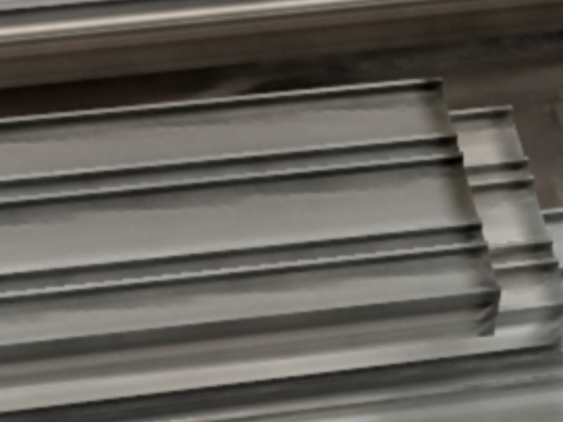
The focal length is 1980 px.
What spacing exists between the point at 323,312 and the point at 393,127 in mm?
91

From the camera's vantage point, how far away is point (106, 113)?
732 millimetres

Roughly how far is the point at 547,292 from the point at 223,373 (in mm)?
122

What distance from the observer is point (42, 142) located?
72.8 centimetres

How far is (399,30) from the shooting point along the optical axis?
2.964ft

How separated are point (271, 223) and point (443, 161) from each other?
6.9 cm

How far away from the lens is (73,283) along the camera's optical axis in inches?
27.06

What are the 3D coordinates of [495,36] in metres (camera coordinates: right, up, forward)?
(0.099, 0.081, 0.917)

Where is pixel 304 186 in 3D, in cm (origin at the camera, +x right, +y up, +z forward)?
(0.8, 0.9, 71.7)

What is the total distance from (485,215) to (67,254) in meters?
0.161

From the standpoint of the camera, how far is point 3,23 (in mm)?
861

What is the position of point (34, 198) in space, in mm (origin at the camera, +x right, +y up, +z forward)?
(-88, 4, 706)

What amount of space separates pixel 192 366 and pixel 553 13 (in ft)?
1.003

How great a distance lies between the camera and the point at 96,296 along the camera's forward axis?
684 mm

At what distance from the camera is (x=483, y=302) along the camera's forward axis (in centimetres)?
68.9

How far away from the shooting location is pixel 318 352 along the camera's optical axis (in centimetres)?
69.8

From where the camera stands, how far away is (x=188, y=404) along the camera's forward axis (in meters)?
0.719

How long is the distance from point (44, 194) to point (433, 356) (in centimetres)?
15.4
